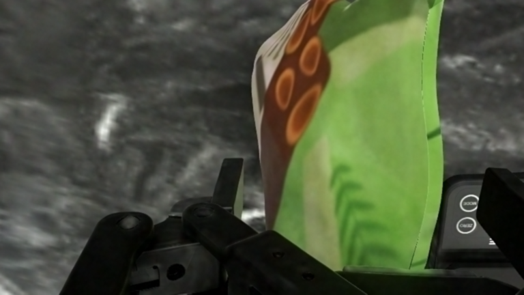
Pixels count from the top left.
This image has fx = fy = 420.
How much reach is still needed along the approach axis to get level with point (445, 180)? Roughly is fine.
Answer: 14 cm
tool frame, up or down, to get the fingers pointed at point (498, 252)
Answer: Down
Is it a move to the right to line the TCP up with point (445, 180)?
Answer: Yes
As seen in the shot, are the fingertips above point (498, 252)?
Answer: Yes
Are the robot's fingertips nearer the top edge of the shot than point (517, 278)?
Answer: Yes
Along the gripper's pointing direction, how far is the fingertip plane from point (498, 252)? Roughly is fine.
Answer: 13 cm
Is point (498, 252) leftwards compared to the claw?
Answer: No
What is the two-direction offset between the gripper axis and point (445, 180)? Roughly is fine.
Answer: Right 10 cm / down 7 cm
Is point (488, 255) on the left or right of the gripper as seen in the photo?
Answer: Right
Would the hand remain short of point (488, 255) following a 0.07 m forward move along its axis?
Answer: Yes
